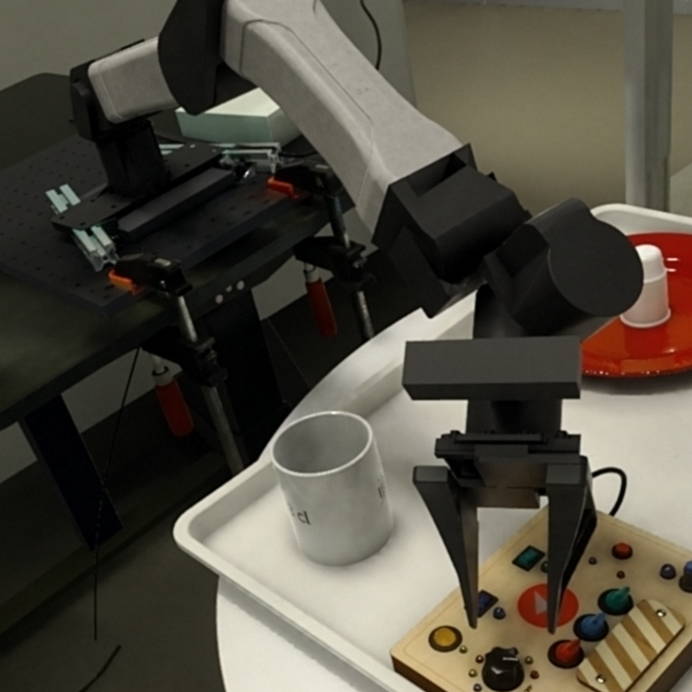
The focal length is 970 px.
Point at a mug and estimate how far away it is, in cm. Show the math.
Pixel: (320, 495)
Opposite edges: (311, 414), (359, 562)
Size in the image = √((359 - 311)² + (562 - 414)²) = 156 px
Actual size ≈ 12.4 cm
Distance = focal length · actual size / size in the image = 970 · 12.4 / 156 = 77.1 cm
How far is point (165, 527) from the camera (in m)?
2.049
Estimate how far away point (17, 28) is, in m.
1.950
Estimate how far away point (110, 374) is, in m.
2.396
